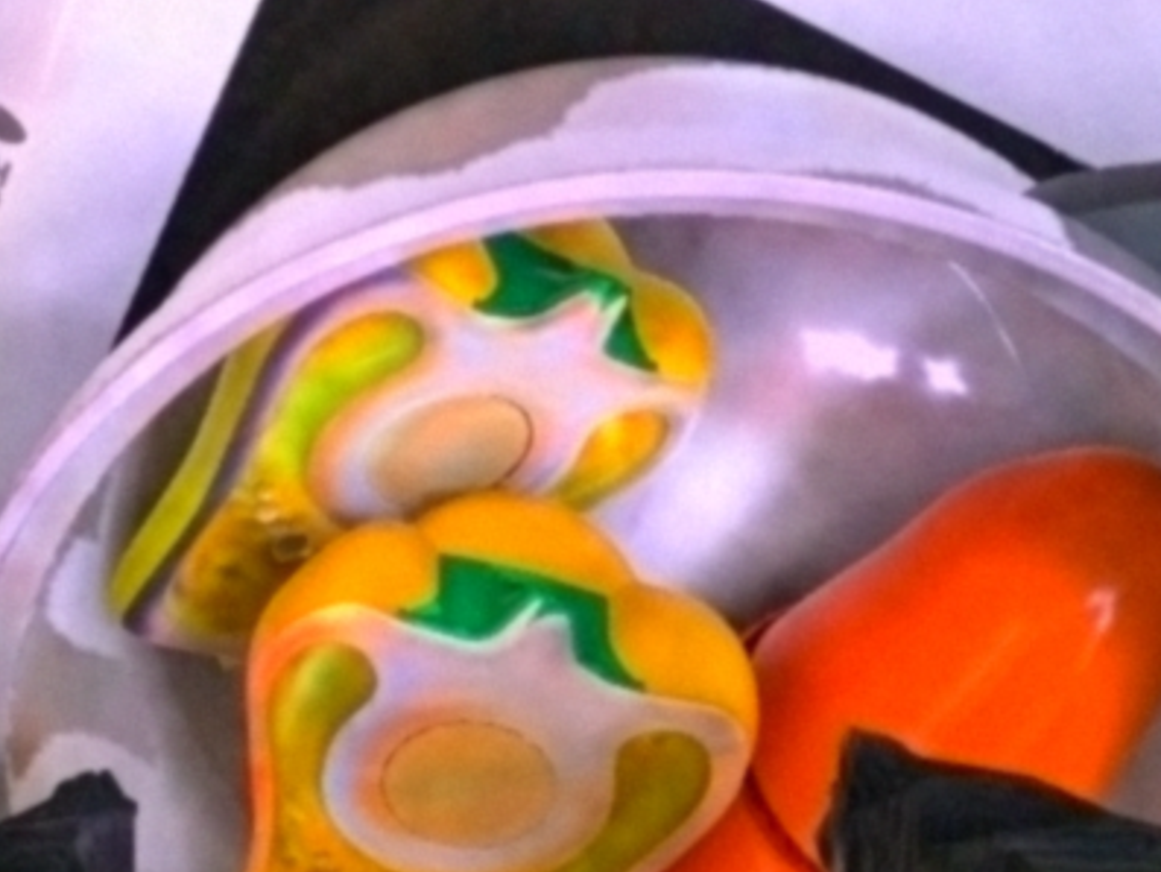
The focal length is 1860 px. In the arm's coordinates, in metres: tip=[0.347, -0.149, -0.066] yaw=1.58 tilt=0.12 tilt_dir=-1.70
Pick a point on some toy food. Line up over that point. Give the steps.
Toy food: at (542, 779)
Spot straight below the gripper: (483, 667)
Gap right in the image ≈ 0.006 m
Gap up in the image ≈ -0.013 m
Image right, in the arm's axes = (cos(yaw), sin(yaw)) = (cos(1.58), sin(1.58)) = (-0.009, 1.000)
Image up, in the arm's axes = (-sin(yaw), cos(yaw)) = (-1.000, -0.009)
Move = gap right * image right + gap up * image up = 0.006 * (-0.009, 1.000) + (-0.013) * (-1.000, -0.009) = (0.013, 0.006) m
New position = tip + move = (0.347, -0.149) + (0.013, 0.006) = (0.360, -0.143) m
Distance to move = sqrt(0.013^2 + 0.006^2) = 0.014 m
Lined up to begin with (within 0.02 m)? 0.014 < 0.02, so yes
